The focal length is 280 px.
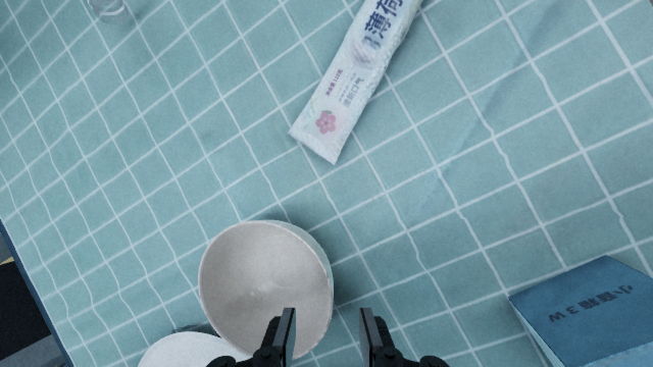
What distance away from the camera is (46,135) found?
13.30 inches

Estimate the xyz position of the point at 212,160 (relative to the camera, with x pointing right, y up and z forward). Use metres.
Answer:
(-0.116, 0.023, 0.284)

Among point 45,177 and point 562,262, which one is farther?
point 45,177

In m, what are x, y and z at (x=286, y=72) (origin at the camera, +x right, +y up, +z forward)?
(-0.037, 0.102, 0.256)

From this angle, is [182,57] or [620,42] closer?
[620,42]

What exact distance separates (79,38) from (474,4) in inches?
15.94

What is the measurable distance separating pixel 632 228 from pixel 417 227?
149mm

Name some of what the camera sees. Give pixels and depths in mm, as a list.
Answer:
- white toothpaste tube [337, 84]: 234 mm

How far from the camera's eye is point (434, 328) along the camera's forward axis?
0.247 meters

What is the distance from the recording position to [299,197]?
26.5 centimetres

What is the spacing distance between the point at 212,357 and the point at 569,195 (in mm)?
363

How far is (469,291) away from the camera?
237 millimetres

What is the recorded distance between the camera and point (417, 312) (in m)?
0.250

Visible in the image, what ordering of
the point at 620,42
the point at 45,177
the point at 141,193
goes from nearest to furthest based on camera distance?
the point at 620,42 → the point at 141,193 → the point at 45,177

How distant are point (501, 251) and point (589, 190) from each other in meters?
0.076

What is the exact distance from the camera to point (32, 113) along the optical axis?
341 mm

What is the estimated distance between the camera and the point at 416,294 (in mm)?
248

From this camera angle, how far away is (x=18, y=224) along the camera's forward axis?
366mm
